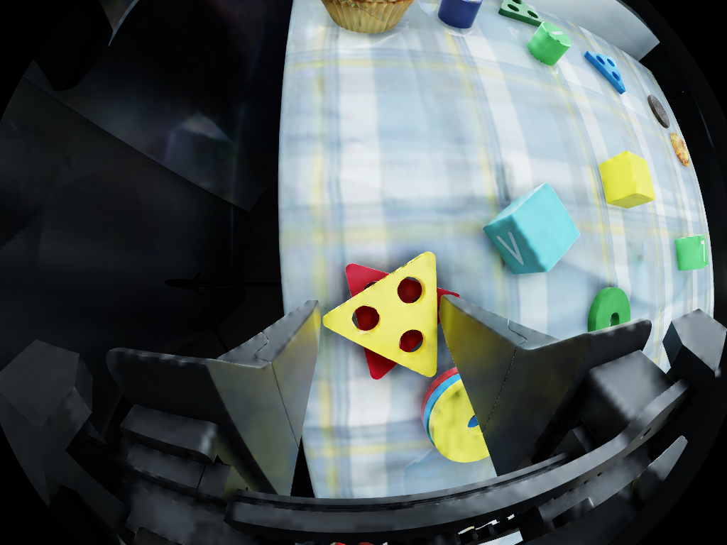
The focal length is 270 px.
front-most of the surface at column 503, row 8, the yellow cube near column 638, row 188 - the yellow cube near column 638, row 188
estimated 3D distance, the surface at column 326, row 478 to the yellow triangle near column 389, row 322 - 3.9 inches
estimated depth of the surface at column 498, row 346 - 2.6 inches
